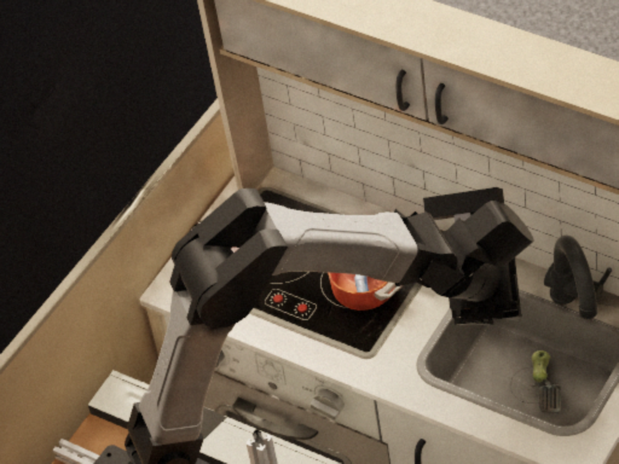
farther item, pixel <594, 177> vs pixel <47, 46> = pixel <47, 46>
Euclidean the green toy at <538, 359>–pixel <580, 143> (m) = 0.38
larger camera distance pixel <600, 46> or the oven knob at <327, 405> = pixel <600, 46>
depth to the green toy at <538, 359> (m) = 2.75
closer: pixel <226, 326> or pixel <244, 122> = pixel <226, 326>
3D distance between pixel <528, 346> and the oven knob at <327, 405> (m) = 0.27
